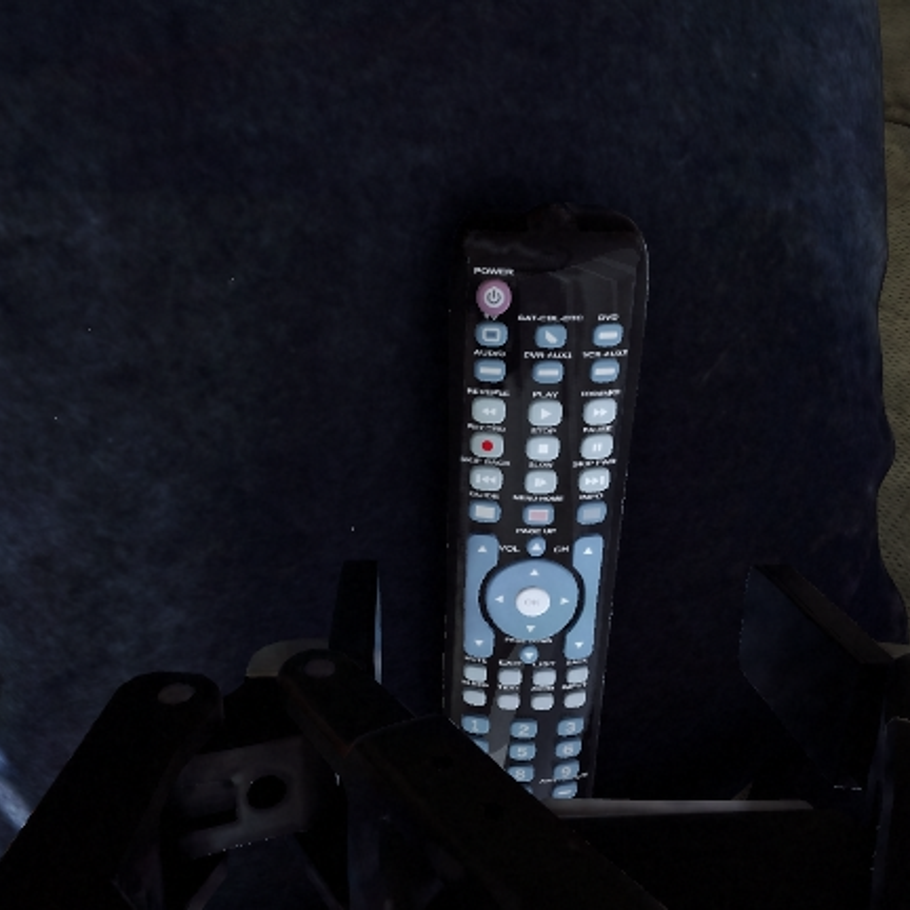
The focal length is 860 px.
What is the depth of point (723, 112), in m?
0.248
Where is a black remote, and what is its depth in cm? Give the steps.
Position in the image: (565, 439)
Edges: (446, 499), (623, 502)
Apparent span = sqrt((623 - 446)^2 + (502 - 499)^2) = 177 px
True span ≈ 4.7 cm
Depth = focal length * true span / apparent span = 860 * 4.7 / 177 = 22.8 cm
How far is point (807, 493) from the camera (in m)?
0.292
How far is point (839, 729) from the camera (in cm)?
12.8
